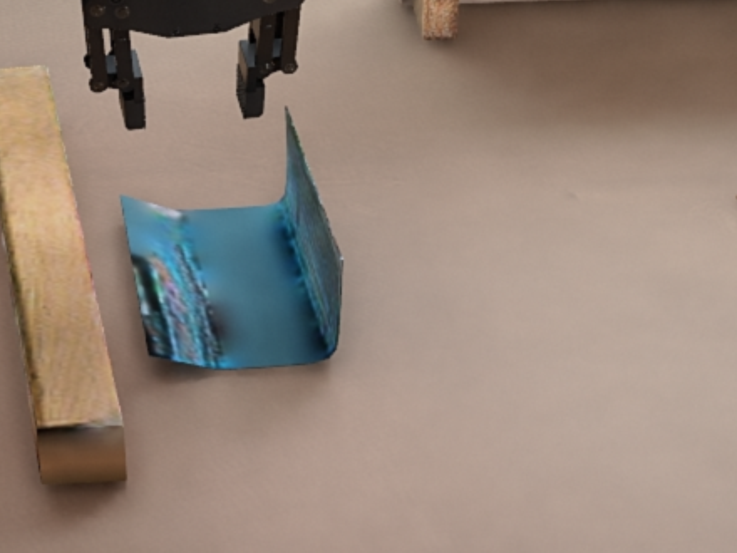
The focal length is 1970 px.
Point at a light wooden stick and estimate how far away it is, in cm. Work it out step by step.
Position in the image: (54, 325)
Edge pixels: (8, 282), (90, 269)
Size in the image = √((90 − 8)² + (282 − 269)²) = 83 px
Real size ≈ 3.3 cm
Depth = focal length × real size ÷ size in the image = 1970 × 3.3 ÷ 83 = 78.3 cm
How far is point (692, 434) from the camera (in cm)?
79.6
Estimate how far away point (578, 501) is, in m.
0.761
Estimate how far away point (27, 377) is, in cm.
76.5
